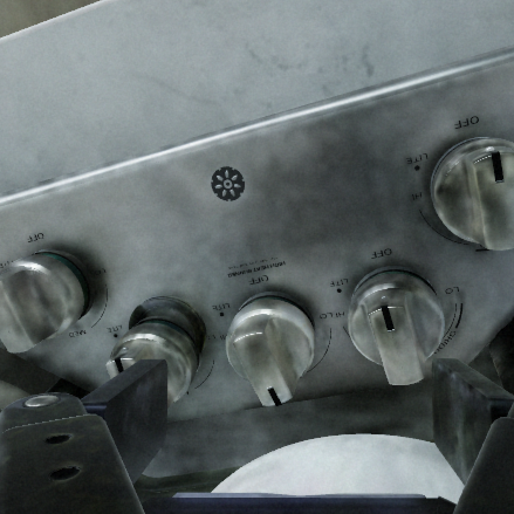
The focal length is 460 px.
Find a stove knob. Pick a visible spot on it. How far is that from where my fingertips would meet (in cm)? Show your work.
Where the fingertips would meet: at (300, 387), depth ≈ 12.7 cm
Stove knob: at (280, 331), depth ≈ 21.0 cm
Ahead = object depth - fingertip depth = 21.0 - 12.7 = 8.3 cm
Right of the fingertips ≈ -0.8 cm
Down from the fingertips ≈ 0.3 cm
Distance = sqrt(ahead^2 + right^2 + down^2) = sqrt(8.3^2 + (-0.8)^2 + 0.3^2) = 8.3 cm
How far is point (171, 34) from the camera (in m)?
0.208
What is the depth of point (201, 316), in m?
0.241
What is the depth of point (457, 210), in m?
0.186
